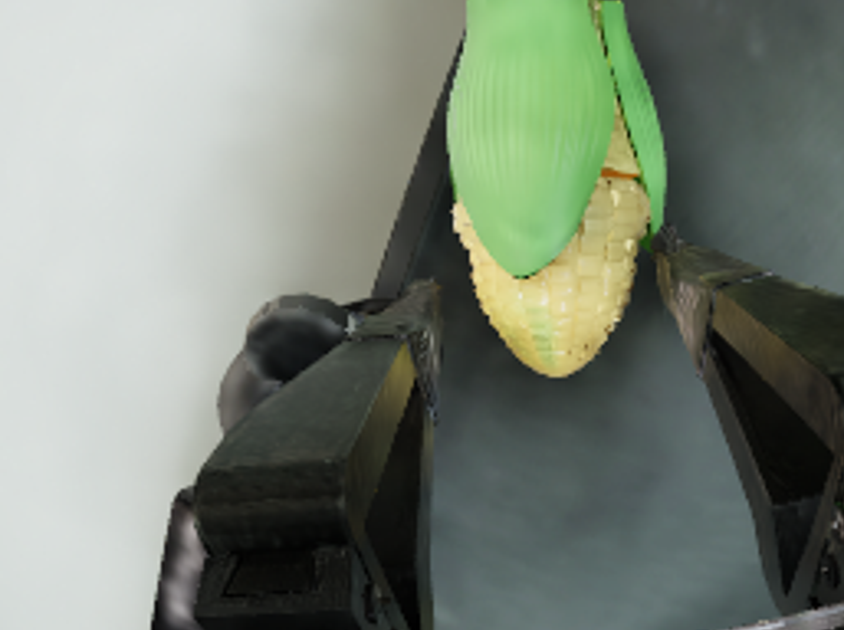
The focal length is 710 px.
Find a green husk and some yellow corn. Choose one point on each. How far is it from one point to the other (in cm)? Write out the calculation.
Green husk: at (530, 90), depth ~ 12.4 cm
Yellow corn: at (556, 319), depth ~ 13.7 cm
Gap across the image ~ 4.2 cm
Depth gap = 13.7 - 12.4 = 1.3 cm
Straight-line distance = sqrt(gap across the image**2 + depth gap**2) = sqrt(4.2**2 + 1.3**2) = 4.4 cm
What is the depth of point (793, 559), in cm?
10.5
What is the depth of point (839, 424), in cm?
7.6
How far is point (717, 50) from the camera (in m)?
0.167
